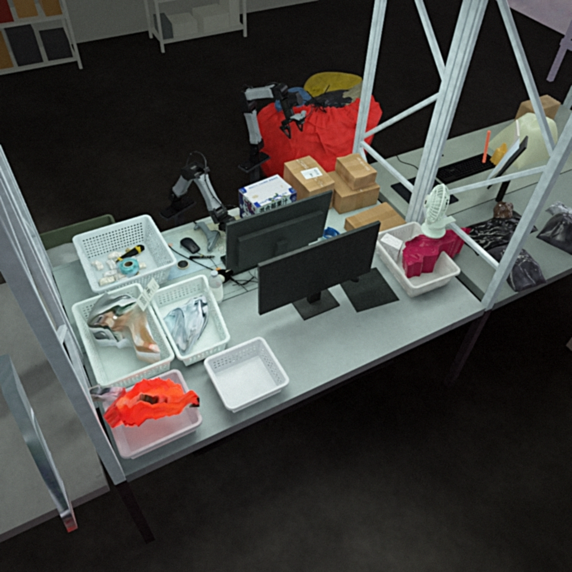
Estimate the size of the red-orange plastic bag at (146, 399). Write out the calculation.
Actual size ≈ 29.8 cm
Edges: (102, 414), (182, 389)
Size in pixels = sqrt((182 - 102)^2 + (414 - 389)^2) = 84 px
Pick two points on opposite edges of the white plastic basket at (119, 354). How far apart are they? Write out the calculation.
Actual size ≈ 31.5 cm
Edges: (86, 350), (160, 325)
Size in pixels = sqrt((160 - 86)^2 + (350 - 325)^2) = 78 px
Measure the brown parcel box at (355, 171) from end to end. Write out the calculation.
Actual size ≈ 23.3 cm
Edges: (340, 156), (369, 185)
Size in pixels = sqrt((369 - 340)^2 + (185 - 156)^2) = 41 px
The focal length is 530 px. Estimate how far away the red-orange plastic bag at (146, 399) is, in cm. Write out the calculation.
Depth = focal length * actual size / size in pixels = 530 * 29.8 / 84 = 188.0 cm
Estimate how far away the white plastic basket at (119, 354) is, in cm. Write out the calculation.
Depth = focal length * actual size / size in pixels = 530 * 31.5 / 78 = 214.0 cm
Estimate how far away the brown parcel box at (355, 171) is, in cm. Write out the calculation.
Depth = focal length * actual size / size in pixels = 530 * 23.3 / 41 = 301.2 cm
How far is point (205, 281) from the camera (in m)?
2.49
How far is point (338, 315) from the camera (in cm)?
250.6
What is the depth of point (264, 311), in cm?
235.4
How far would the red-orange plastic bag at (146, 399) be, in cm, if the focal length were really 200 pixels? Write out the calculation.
Depth = focal length * actual size / size in pixels = 200 * 29.8 / 84 = 71.0 cm
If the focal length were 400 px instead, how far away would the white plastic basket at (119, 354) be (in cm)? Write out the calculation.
Depth = focal length * actual size / size in pixels = 400 * 31.5 / 78 = 161.5 cm
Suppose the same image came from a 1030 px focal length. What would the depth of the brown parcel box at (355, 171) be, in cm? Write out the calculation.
Depth = focal length * actual size / size in pixels = 1030 * 23.3 / 41 = 585.3 cm
